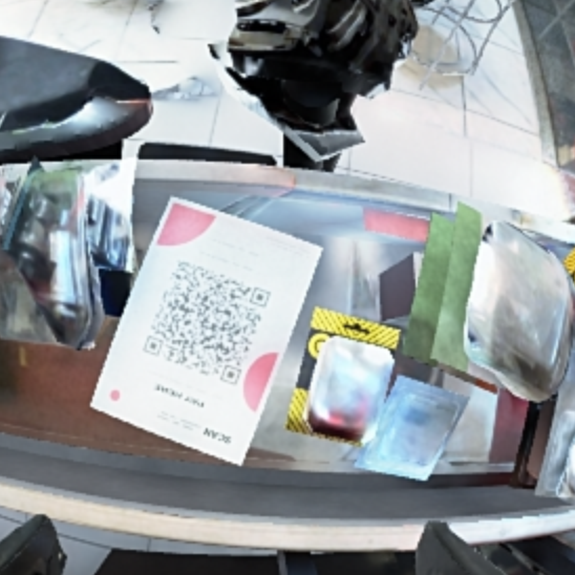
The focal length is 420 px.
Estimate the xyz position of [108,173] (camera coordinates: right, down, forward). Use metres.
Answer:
(-0.166, -0.112, 0.362)

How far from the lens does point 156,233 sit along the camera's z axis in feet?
1.28

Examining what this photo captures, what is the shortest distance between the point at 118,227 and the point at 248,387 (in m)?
0.19

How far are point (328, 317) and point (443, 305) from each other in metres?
0.11

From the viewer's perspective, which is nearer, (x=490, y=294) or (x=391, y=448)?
(x=490, y=294)

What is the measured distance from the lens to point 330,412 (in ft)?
1.10

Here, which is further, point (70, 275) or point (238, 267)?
point (238, 267)

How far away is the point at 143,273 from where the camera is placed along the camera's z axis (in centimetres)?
38.3

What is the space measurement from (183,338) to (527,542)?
30.42 inches

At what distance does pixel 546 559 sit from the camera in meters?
0.56

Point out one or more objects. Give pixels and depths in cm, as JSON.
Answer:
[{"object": "pale pack", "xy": [397, 450], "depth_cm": 36.0}, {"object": "shiny plastic pack", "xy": [59, 252], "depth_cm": 33.2}, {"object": "white qr code sheet", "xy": [219, 313], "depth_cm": 38.4}]

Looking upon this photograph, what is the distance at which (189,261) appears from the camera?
0.39 m

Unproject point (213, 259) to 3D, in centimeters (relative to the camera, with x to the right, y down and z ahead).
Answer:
(-7.0, -2.7, 39.2)

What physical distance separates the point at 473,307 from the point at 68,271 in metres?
0.34

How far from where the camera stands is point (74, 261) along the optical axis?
332mm

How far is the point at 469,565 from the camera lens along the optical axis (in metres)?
0.07

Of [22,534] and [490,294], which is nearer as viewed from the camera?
[22,534]

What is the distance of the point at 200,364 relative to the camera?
37.5 cm
